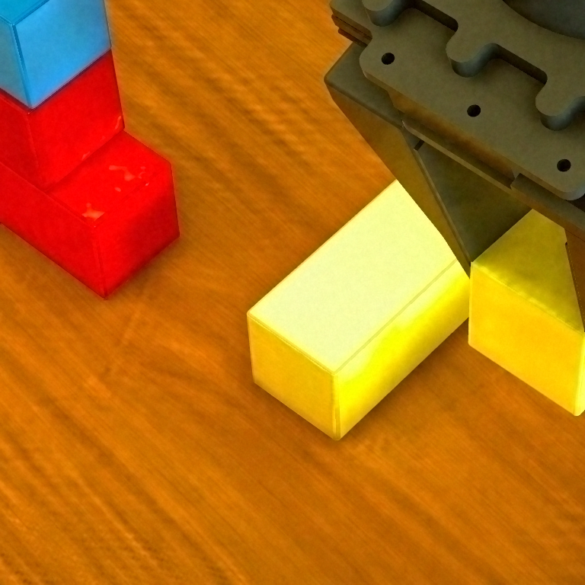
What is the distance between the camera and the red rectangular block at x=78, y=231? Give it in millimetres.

544 millimetres

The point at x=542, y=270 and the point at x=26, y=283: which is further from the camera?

The point at x=26, y=283

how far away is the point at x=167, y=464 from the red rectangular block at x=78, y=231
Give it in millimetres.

65 millimetres

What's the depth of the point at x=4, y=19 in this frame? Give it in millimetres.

499 millimetres

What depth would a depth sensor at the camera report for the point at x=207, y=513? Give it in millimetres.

517 millimetres

